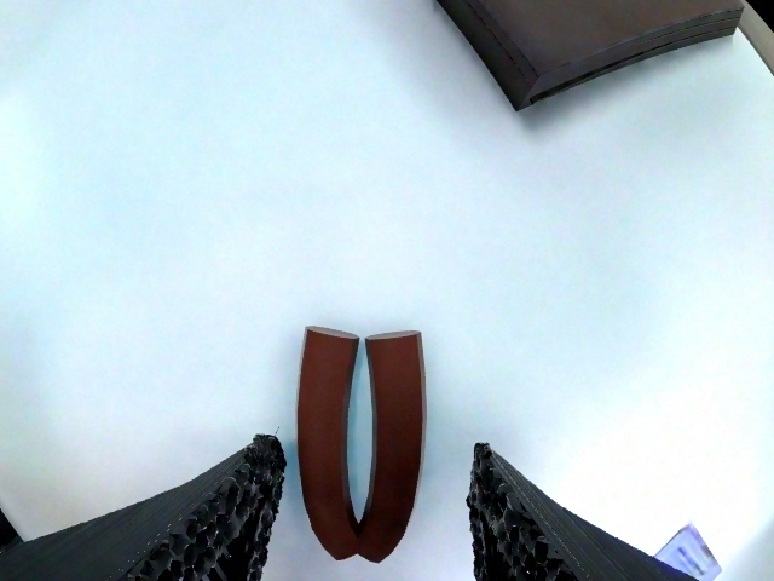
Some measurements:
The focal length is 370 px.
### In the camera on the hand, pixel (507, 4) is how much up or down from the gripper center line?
123 mm up.

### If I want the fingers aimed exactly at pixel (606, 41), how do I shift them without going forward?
66 mm right and 117 mm up.

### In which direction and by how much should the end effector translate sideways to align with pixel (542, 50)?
44 mm right.

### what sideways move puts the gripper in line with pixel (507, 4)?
36 mm right.

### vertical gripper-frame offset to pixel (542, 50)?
108 mm up.

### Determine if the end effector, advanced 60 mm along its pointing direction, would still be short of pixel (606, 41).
No.

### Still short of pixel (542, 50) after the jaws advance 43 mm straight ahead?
No.

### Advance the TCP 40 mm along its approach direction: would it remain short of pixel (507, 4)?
No.

